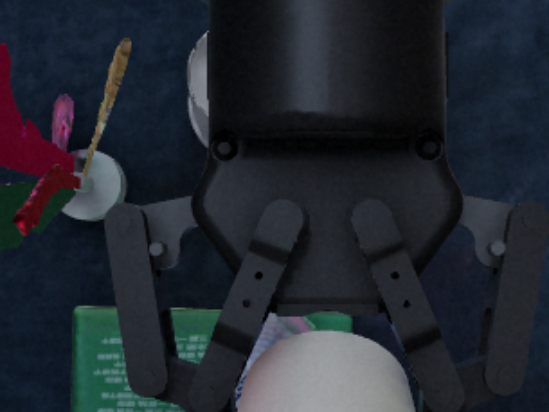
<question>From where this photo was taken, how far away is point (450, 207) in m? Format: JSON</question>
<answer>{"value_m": 0.300}</answer>
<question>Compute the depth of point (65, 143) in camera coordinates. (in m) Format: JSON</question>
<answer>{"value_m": 0.546}</answer>
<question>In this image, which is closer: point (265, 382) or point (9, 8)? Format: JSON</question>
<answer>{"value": "point (265, 382)"}</answer>
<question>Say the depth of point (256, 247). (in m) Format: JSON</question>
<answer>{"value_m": 0.295}</answer>
